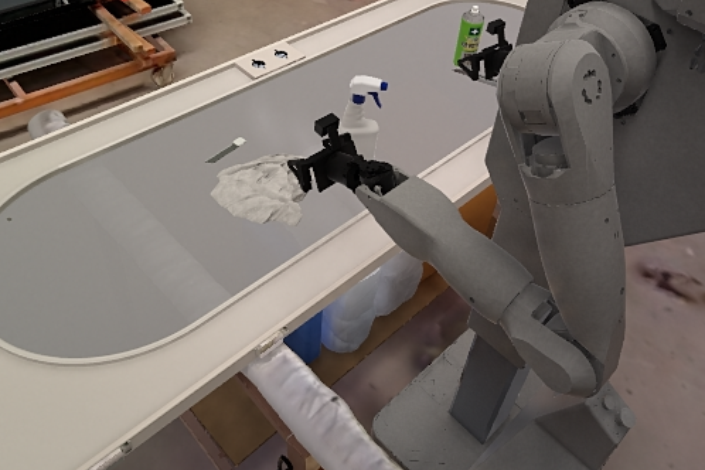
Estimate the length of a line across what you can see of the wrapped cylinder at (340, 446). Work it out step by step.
Actual span ≈ 8.9 cm
Edges: (320, 465), (362, 427)
Apparent span = √((362 − 320)² + (465 − 427)²) = 57 px
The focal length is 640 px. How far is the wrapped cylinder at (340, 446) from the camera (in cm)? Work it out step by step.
Depth = focal length × actual span ÷ apparent span = 640 × 8.9 ÷ 57 = 99.9 cm
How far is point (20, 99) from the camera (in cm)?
263.0
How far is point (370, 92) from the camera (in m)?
1.382
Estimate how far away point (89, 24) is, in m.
2.854
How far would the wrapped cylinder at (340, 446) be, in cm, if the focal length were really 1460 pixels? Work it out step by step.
Depth = focal length × actual span ÷ apparent span = 1460 × 8.9 ÷ 57 = 228.0 cm
